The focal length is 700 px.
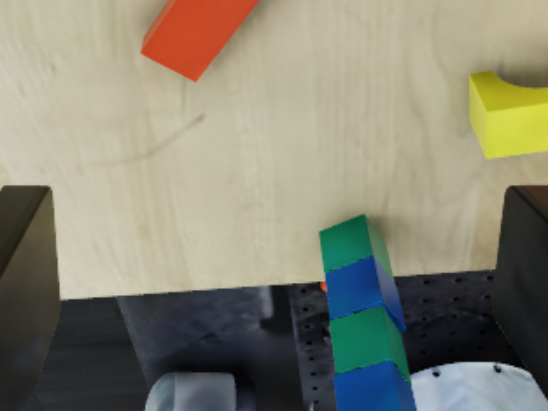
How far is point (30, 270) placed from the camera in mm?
87

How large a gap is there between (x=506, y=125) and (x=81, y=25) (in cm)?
20.0

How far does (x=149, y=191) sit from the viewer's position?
38.8 centimetres

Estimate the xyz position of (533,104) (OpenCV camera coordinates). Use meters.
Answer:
(0.114, -0.046, 0.316)

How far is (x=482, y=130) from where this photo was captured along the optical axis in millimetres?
334

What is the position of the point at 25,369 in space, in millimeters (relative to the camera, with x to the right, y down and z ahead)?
(-30, 19, 86)

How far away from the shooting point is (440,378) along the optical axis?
60.5cm

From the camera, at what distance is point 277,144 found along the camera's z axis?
1.202 ft

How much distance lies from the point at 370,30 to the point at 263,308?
375 mm

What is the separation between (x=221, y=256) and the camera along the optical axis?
1.410 feet

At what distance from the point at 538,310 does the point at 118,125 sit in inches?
11.26

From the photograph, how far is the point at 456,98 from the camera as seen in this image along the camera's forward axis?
1.147ft

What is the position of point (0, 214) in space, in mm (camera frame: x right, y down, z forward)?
(-35, 1, 87)

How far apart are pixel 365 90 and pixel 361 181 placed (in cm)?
6.2

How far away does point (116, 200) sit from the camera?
392 millimetres

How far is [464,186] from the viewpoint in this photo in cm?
39.4
